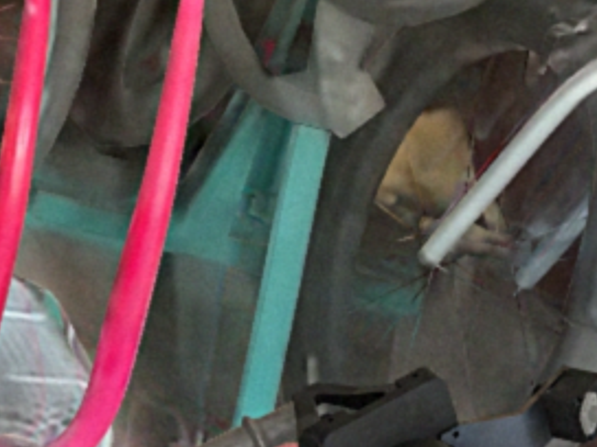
Pixel (545, 123) is at a depth of 9.7 ft.
Pixel (343, 261) is more remote from the camera than pixel (328, 430) by 5.1 ft.
In terms of distance to the camera, between pixel (505, 12) and pixel (345, 399) the larger belongs to pixel (505, 12).
Relative to the camera, pixel (499, 239) sits at a depth of 10.3 ft.
The range from the camera to pixel (499, 242) is 10.3 ft.
